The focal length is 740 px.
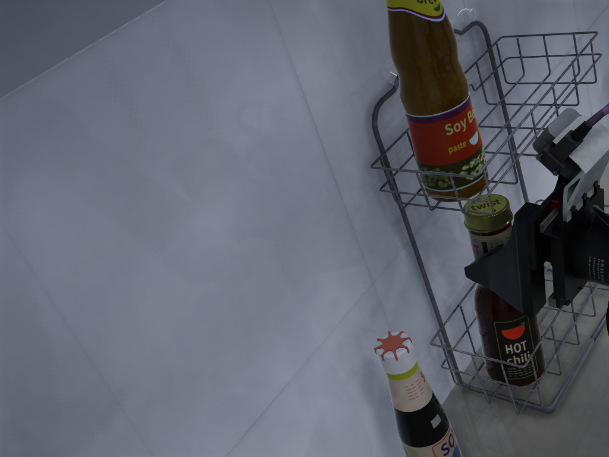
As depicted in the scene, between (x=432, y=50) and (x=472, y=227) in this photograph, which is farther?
(x=472, y=227)

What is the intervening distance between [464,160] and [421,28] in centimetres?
11.6

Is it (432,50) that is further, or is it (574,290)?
(574,290)

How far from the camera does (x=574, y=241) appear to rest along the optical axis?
589 mm

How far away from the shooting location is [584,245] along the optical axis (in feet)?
1.91

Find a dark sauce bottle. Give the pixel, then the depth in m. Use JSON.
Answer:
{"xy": [413, 424], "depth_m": 0.618}

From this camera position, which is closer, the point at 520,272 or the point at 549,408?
the point at 520,272

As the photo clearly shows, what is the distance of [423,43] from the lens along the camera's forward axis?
0.55 metres

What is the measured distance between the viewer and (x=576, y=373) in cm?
75.1

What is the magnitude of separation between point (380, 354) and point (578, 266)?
17.3 centimetres

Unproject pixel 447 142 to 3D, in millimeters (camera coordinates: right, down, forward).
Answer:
(115, -69, 594)

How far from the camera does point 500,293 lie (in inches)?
25.71

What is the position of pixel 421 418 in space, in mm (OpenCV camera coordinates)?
(97, 158, 615)

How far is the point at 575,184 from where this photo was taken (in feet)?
1.89

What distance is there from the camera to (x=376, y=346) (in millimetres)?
601

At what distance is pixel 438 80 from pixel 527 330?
27.0 centimetres

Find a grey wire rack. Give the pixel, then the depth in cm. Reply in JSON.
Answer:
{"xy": [450, 351], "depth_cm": 76.3}

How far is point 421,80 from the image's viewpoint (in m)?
0.57

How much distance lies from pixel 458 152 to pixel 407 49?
96 mm
